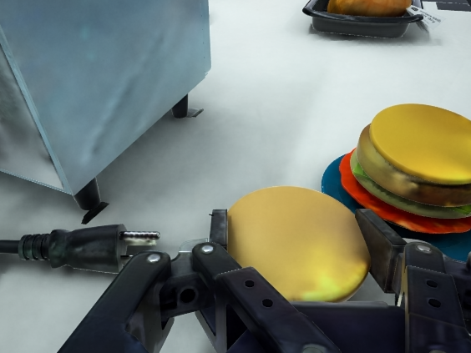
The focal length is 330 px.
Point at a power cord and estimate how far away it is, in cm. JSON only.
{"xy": [108, 253], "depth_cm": 16.7}
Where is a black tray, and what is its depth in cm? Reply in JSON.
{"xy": [321, 18], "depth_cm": 44.8}
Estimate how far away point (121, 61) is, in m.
0.188
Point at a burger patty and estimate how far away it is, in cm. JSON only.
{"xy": [377, 162], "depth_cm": 16.9}
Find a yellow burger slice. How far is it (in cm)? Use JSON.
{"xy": [400, 130], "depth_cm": 17.9}
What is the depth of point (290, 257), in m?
0.143
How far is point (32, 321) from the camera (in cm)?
15.9
